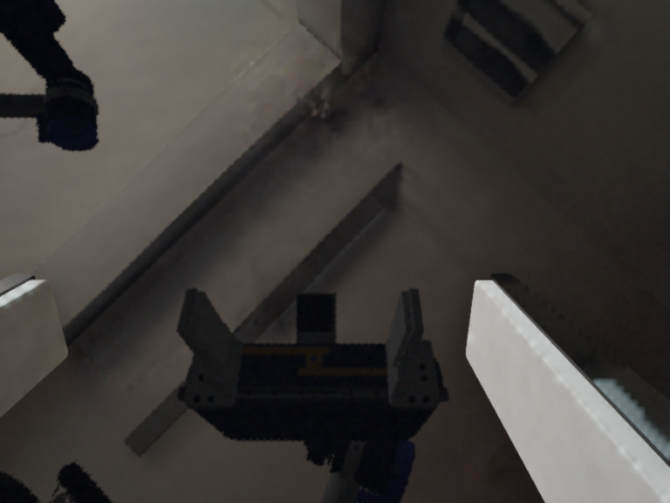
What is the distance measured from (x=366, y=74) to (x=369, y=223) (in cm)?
5.0

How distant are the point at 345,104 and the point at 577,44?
8.0 centimetres

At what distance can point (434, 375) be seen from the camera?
0.378ft

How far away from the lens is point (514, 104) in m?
0.126

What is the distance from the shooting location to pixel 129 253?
0.120m

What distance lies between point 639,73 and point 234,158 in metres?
0.135

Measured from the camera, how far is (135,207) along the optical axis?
0.122 meters

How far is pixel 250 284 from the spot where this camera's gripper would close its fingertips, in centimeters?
4.3

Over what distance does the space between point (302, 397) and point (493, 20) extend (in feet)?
0.448

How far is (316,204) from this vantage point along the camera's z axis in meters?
0.122

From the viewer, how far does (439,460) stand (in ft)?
0.369

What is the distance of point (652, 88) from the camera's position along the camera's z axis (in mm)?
126

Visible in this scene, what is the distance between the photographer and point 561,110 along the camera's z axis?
126 millimetres

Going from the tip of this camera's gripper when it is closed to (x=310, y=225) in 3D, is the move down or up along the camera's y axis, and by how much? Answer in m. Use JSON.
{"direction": "up", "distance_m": 0.022}

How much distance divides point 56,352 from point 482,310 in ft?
0.273

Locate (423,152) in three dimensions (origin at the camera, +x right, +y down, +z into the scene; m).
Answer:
(0.028, -0.032, 0.124)

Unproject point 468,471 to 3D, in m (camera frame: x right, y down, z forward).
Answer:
(0.038, 0.063, 0.112)

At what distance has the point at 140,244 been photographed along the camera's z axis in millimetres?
121

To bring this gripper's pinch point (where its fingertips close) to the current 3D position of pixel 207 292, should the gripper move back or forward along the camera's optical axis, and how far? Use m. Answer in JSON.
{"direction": "forward", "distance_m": 0.041}

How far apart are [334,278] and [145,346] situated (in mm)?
61

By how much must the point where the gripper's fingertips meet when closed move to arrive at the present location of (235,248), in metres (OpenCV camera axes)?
(-0.017, -0.014, 0.042)

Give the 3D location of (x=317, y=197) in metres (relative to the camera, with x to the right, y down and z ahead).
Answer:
(-0.006, -0.017, 0.122)
